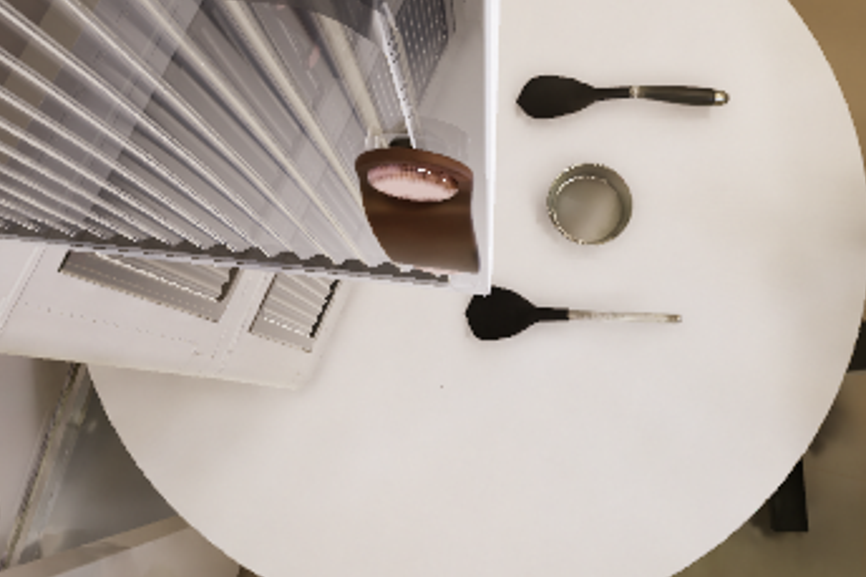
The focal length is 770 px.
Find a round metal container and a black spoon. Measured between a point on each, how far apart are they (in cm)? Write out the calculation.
Round metal container: pixel (585, 190), depth ≈ 87.7 cm
Black spoon: pixel (555, 91), depth ≈ 89.1 cm
Difference in the image plane ≈ 11.9 cm
Depth difference = 89.1 − 87.7 = 1.4 cm
Total distance = √(difference in the image plane² + depth difference²) = √(11.9² + 1.4²) = 12.0 cm
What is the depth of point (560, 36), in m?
0.93
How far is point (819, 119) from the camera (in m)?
0.90
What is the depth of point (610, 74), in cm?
91.2
